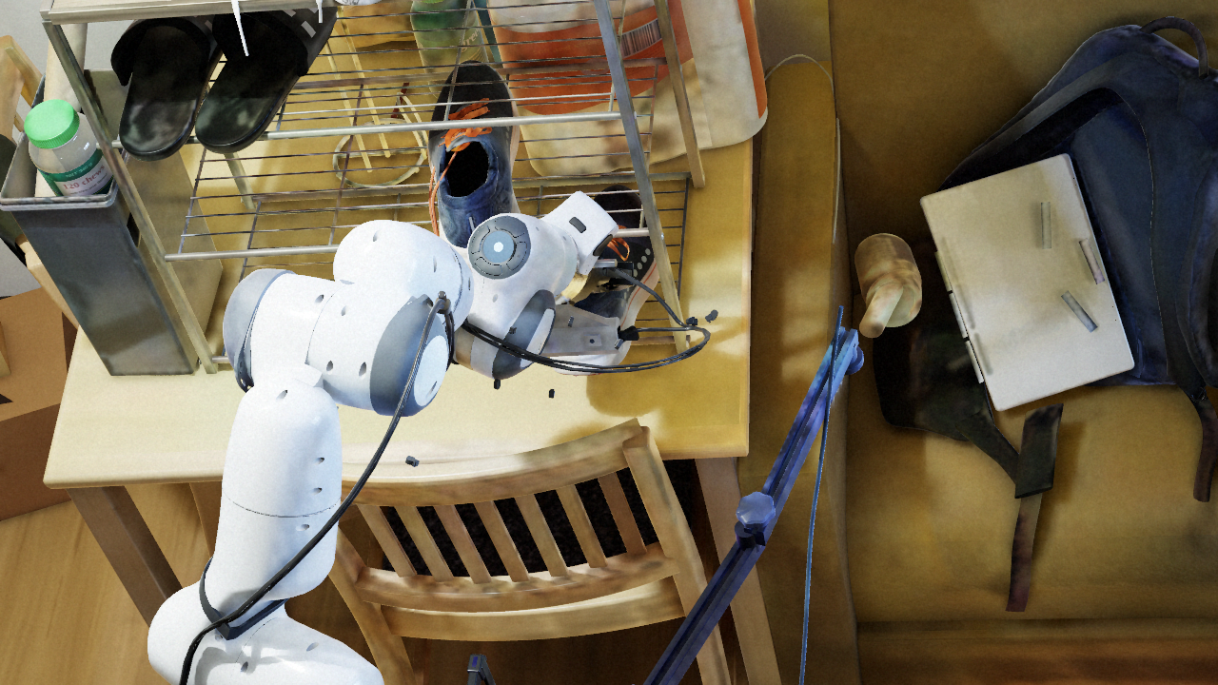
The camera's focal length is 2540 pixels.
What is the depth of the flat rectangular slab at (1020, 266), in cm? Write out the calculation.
Real span ≈ 29.9 cm
Endpoints: (992, 175), (1060, 391)
Span in the image = √((1060 - 992)² + (391 - 175)²) = 226 px
Depth = focal length · real span / span in the image = 2540 · 29.9 / 226 = 336.0 cm
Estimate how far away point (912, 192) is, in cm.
349.7
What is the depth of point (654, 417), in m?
3.077
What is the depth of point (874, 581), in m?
3.344
